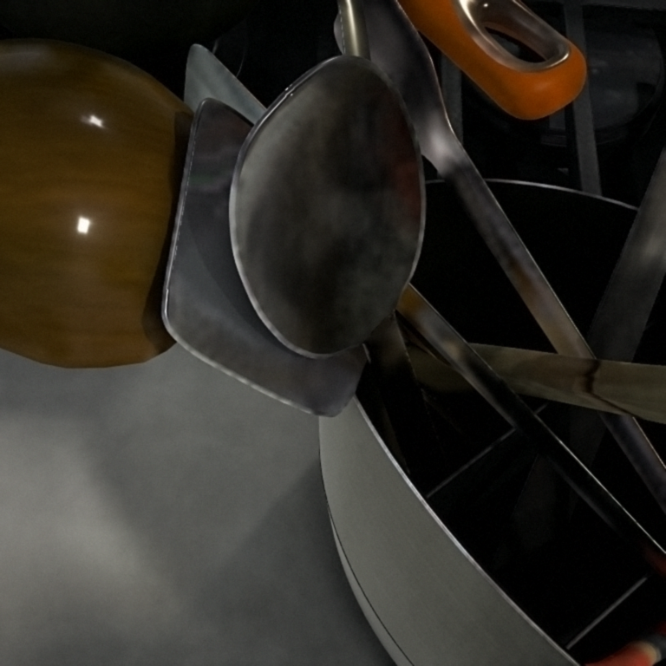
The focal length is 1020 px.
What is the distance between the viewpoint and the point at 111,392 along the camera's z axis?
1.368 ft

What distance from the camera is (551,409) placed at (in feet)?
1.021

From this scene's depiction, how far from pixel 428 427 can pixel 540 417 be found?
1.33 inches

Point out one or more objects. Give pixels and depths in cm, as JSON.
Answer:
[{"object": "steel spoon", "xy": [294, 225], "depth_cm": 21.3}]

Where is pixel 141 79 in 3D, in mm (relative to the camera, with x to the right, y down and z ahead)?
(-39, -52, 209)

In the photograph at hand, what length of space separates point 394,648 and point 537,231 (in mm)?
149

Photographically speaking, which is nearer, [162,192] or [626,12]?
[162,192]

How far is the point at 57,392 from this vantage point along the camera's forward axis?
415mm

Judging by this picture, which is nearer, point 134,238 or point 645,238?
point 134,238

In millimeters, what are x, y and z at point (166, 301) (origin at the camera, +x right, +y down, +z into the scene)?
(-31, -6, 189)

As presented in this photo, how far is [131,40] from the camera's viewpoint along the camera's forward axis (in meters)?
0.437

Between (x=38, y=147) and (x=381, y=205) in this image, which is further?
(x=381, y=205)

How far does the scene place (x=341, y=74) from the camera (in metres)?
0.188

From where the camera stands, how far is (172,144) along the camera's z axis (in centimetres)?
20.1

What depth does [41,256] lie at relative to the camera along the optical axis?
184 mm

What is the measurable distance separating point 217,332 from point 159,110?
46 mm

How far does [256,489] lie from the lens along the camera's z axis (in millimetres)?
402

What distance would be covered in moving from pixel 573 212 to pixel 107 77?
6.15 inches
